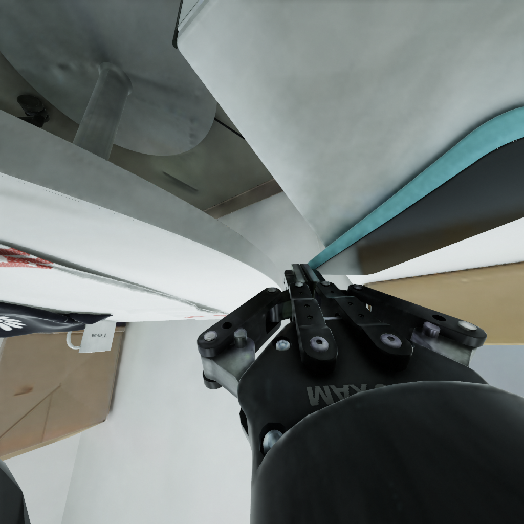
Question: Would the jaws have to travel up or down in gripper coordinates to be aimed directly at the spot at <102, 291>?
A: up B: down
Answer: B

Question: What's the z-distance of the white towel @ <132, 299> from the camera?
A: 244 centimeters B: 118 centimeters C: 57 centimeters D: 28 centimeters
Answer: D

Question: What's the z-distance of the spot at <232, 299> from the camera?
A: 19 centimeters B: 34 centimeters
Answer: B

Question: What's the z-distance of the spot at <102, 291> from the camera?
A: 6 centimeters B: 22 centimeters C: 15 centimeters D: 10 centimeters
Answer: B

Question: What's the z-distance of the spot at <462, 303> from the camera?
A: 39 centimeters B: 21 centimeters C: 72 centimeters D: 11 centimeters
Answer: B

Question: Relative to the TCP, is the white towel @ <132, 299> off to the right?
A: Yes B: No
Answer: B

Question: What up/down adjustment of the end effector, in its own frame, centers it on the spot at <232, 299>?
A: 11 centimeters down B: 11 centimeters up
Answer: A

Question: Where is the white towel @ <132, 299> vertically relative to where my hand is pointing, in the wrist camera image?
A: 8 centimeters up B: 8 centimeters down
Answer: B

